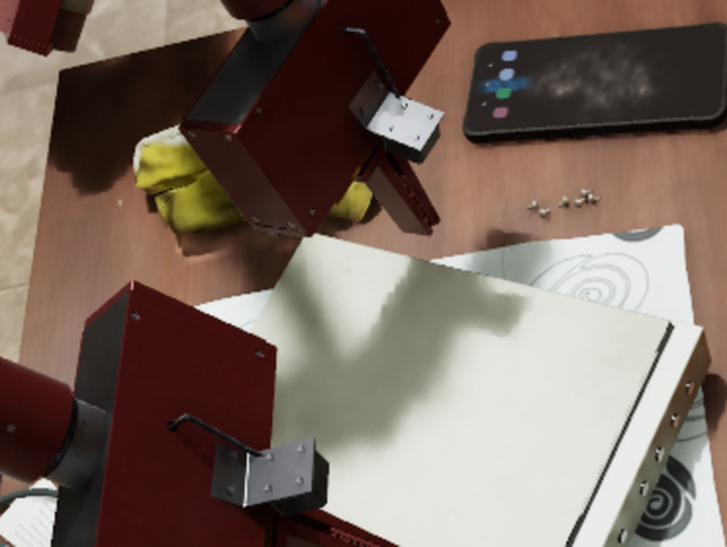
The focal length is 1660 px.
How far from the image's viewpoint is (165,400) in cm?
73.6

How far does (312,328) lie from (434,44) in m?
0.188

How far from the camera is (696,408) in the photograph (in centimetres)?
94.5

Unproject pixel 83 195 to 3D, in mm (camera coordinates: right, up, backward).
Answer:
(-202, 57, -1196)

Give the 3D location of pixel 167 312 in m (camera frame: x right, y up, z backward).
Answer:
(-0.090, -0.018, -0.761)

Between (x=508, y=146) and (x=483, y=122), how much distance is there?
23 millimetres

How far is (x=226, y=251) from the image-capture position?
3.684 ft

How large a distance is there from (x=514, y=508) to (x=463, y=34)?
40.9 centimetres

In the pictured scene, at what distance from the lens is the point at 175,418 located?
0.735 meters

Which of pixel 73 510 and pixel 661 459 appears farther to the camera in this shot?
pixel 661 459

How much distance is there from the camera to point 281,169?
2.820 feet

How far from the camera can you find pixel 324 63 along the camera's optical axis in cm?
87.4

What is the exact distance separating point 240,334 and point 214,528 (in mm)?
105

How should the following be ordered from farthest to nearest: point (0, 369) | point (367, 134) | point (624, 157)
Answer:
1. point (624, 157)
2. point (367, 134)
3. point (0, 369)

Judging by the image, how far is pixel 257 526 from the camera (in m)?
0.736

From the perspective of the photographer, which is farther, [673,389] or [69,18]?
[69,18]

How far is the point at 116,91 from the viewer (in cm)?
125.1
